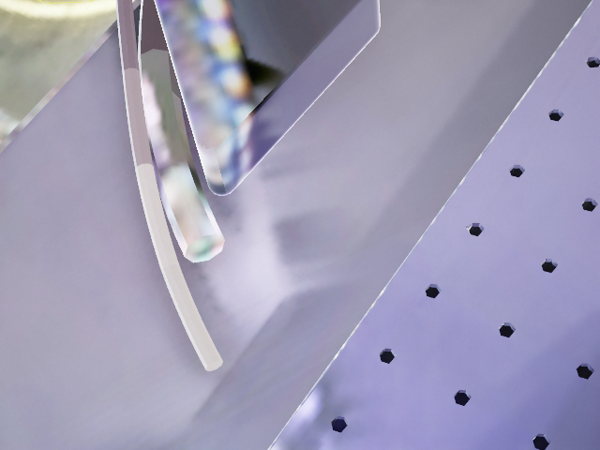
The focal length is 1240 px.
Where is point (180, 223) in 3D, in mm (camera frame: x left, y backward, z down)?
(38, -396, 0)

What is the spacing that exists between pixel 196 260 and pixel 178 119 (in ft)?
0.174

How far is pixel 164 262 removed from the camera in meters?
0.395

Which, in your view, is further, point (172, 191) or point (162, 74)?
point (162, 74)

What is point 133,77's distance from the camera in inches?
16.69

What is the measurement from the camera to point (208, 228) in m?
0.393

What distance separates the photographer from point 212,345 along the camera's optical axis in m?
0.383

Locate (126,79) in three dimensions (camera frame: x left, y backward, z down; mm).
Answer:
(60, -424, -50)

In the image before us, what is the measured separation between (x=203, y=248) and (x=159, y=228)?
0.65 inches

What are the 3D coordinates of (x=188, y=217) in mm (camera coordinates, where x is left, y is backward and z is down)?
(35, -395, -2)

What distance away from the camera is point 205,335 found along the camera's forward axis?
1.259 feet

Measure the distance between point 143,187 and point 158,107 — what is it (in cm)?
3.2

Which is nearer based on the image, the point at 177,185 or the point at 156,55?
the point at 177,185

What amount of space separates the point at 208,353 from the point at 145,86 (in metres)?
0.103

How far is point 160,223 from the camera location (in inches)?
15.78

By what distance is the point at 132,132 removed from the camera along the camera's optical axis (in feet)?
1.362

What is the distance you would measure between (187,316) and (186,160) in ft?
0.181

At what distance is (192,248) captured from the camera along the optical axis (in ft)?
1.291

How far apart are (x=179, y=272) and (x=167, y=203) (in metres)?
0.024

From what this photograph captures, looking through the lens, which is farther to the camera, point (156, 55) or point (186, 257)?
point (156, 55)

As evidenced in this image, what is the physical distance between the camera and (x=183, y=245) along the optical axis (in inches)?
15.53
